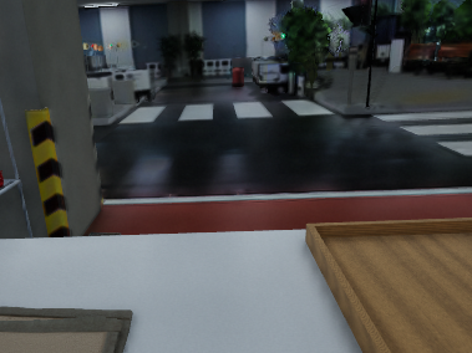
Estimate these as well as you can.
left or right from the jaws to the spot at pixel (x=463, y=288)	right
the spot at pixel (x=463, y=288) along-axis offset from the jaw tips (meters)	0.26
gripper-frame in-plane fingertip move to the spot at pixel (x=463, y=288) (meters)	right by 0.26 / down by 0.07
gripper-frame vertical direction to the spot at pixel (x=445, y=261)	down
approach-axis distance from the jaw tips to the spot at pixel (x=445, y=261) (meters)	0.31
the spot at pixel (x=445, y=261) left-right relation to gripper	right
